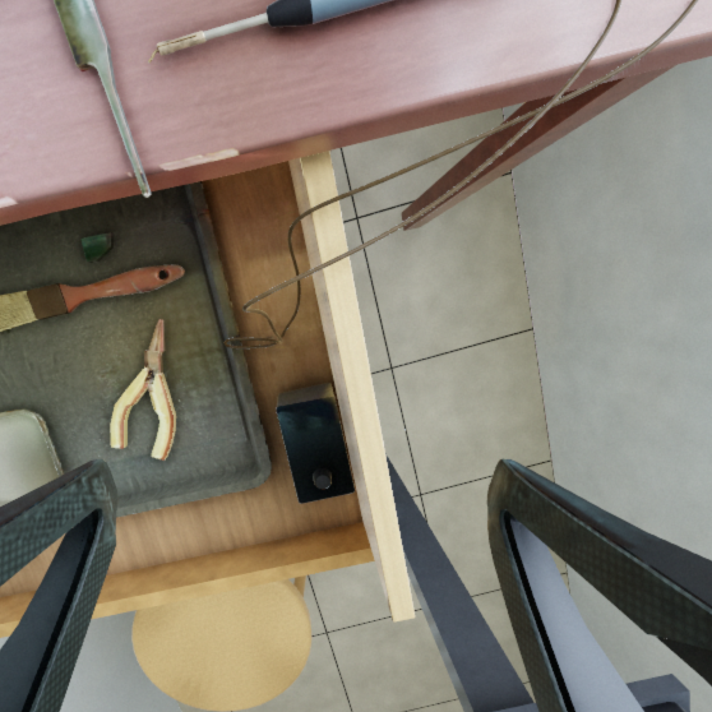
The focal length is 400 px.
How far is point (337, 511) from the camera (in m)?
0.407
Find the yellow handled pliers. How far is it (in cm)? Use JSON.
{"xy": [155, 379], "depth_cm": 35.9}
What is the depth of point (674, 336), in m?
0.684
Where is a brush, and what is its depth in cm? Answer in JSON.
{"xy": [5, 306], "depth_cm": 34.2}
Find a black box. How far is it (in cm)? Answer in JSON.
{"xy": [311, 471], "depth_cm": 33.7}
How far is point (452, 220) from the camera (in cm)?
102.9
